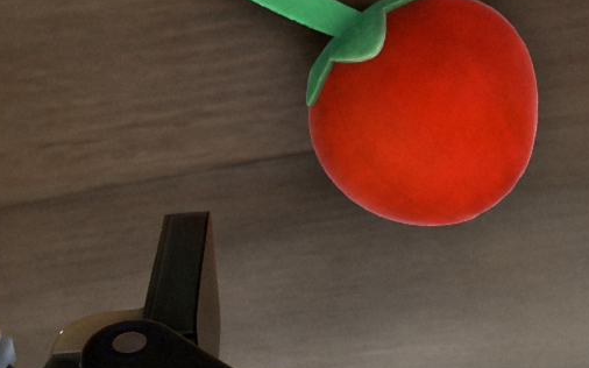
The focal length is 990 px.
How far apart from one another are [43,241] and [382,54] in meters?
0.12

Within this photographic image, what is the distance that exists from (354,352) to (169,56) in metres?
0.11

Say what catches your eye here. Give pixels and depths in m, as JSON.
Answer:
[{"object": "red tomato toy", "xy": [423, 99], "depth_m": 0.208}]

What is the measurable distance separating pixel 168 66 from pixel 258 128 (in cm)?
2.9

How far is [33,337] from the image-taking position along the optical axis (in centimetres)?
28.9

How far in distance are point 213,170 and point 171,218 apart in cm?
11.2

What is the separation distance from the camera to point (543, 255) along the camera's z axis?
0.933 feet

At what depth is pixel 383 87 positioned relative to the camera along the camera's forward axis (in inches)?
8.28

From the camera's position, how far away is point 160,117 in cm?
25.7

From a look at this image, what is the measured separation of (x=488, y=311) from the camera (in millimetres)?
293

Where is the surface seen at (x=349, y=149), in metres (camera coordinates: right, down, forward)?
(0.012, -0.007, 0.215)

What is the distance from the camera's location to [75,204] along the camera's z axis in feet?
0.88

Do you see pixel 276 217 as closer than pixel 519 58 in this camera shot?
No

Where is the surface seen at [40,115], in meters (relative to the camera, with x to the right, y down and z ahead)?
(-0.066, -0.018, 0.254)

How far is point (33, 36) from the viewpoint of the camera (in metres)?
0.24

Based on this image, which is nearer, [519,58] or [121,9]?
[519,58]

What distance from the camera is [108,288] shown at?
28.2cm
